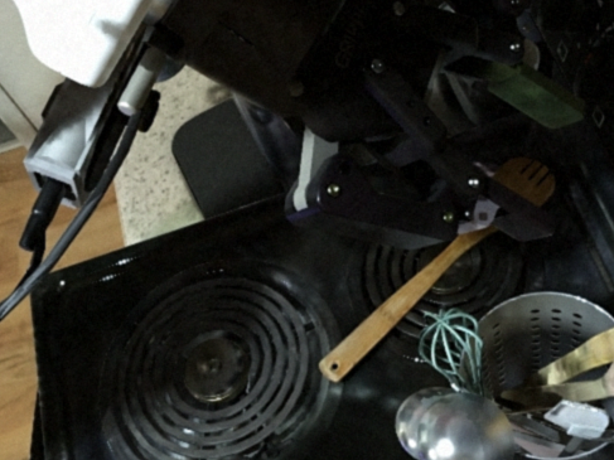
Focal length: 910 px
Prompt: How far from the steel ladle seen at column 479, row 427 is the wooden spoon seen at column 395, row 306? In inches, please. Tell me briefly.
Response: approx 11.3 in

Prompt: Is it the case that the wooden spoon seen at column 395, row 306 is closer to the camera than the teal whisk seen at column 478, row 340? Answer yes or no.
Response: no

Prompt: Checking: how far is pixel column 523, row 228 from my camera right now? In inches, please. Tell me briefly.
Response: 14.2 in from the camera.

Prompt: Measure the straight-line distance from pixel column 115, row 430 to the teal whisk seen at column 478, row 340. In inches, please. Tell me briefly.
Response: Straight line: 16.2 in.

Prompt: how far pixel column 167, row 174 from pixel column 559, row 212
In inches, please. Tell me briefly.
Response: Looks like 17.6 in.

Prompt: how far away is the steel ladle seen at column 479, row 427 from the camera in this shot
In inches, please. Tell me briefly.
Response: Maybe 22.2 in.

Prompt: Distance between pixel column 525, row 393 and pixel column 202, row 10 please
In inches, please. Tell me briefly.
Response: My estimate is 21.4 in.

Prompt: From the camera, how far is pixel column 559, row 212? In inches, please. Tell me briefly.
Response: Maybe 34.4 in.

